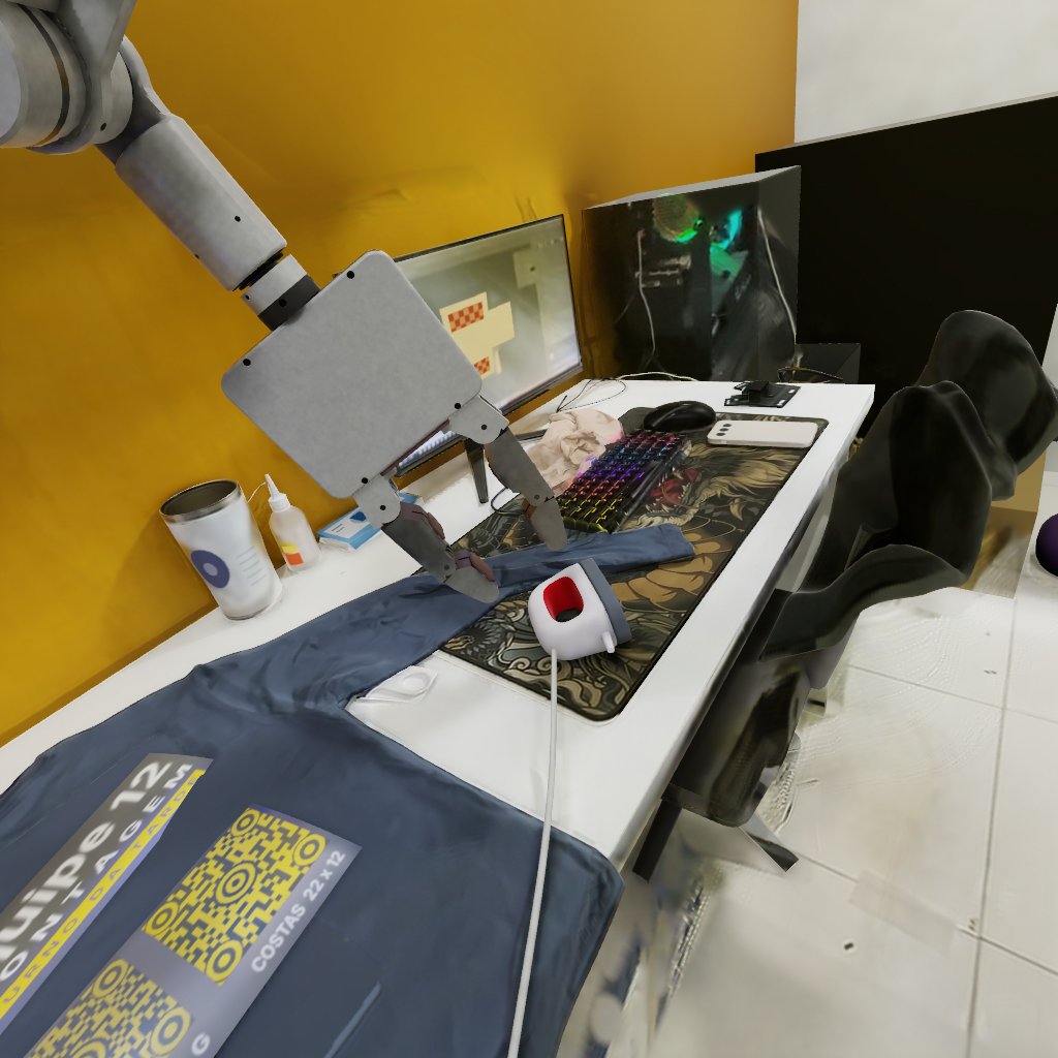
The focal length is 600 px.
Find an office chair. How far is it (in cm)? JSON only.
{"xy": [919, 522], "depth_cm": 71.7}
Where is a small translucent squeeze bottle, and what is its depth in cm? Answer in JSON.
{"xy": [287, 526], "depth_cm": 82.1}
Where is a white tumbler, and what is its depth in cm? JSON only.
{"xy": [230, 563], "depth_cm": 73.0}
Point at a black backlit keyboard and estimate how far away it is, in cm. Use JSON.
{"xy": [593, 516], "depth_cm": 77.4}
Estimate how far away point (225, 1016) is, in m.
0.370
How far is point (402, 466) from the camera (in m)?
0.873
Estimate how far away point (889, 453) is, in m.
0.627
